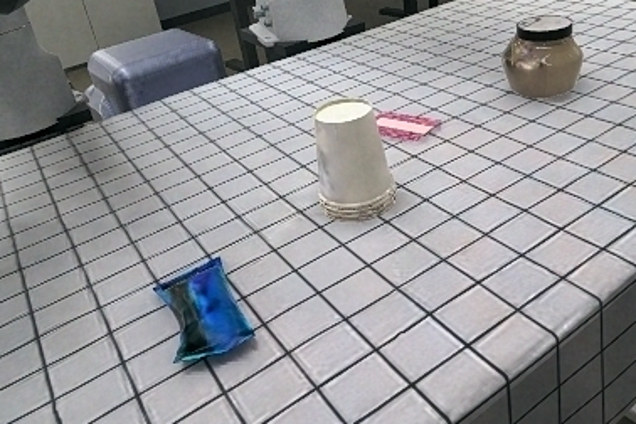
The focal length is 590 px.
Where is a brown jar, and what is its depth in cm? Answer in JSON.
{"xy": [540, 74], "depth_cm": 68.9}
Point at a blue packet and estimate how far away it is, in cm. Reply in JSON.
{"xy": [212, 300], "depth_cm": 43.2}
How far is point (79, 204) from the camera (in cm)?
64.1
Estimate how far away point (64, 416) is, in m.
0.382
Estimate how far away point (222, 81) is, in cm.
95.2
